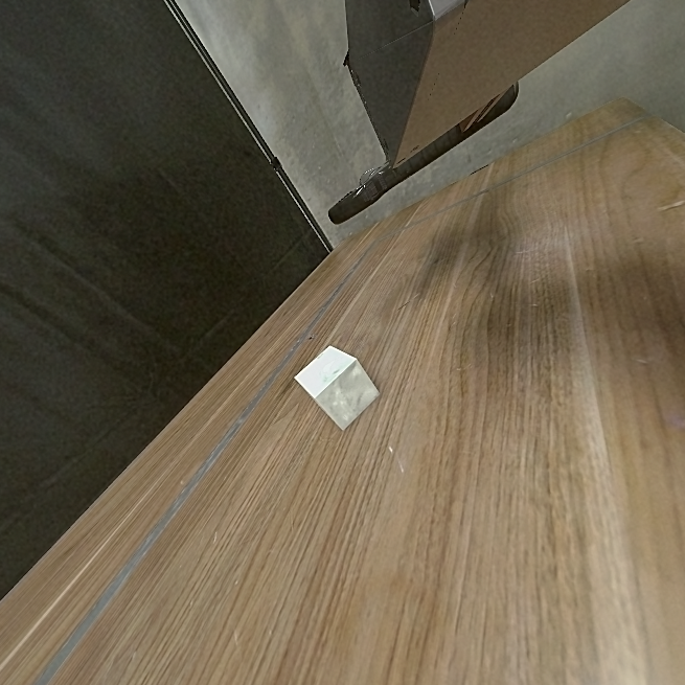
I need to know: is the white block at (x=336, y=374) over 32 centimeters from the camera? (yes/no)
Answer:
no
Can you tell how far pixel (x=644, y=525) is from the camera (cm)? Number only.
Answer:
10.7
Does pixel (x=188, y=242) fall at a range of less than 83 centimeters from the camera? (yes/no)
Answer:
yes
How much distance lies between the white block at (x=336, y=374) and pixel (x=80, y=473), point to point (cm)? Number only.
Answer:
51.5
